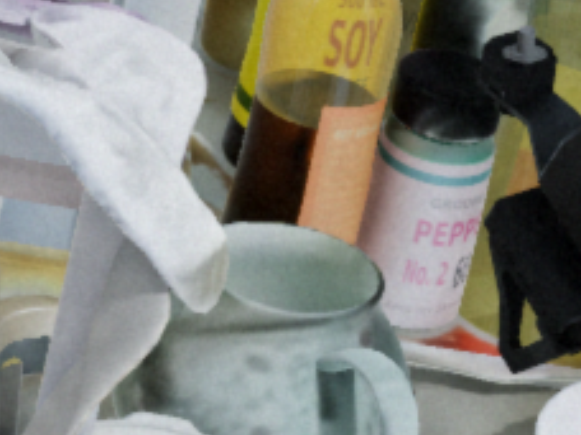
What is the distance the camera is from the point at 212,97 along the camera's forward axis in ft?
10.890

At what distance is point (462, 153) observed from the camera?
309.7cm

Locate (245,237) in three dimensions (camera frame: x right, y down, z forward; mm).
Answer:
(-21, 9, 2957)

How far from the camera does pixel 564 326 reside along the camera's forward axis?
279.1 centimetres

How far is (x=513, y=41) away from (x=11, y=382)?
312 mm

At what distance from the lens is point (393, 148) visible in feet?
10.182

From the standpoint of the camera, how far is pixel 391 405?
2850 millimetres

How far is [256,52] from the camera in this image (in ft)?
10.569

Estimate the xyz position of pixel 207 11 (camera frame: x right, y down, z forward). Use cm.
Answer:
(-4.3, -10.8, 335.0)

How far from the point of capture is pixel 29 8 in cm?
259.0

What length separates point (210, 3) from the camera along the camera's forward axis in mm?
3347

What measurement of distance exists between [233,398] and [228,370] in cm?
1.3

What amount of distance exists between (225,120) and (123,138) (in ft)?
2.533

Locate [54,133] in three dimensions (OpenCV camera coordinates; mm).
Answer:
(-92, -33, 2502)

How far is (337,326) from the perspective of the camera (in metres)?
2.896
